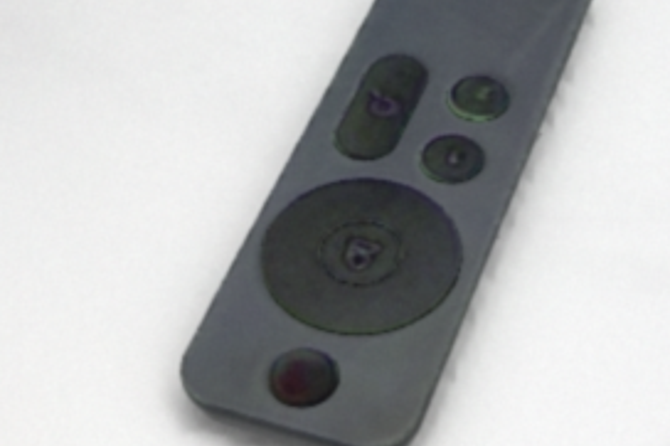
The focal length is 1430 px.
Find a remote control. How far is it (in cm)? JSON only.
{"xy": [405, 168], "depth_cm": 28.8}
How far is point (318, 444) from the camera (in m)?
0.251
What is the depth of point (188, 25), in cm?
32.7
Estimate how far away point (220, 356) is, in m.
0.260
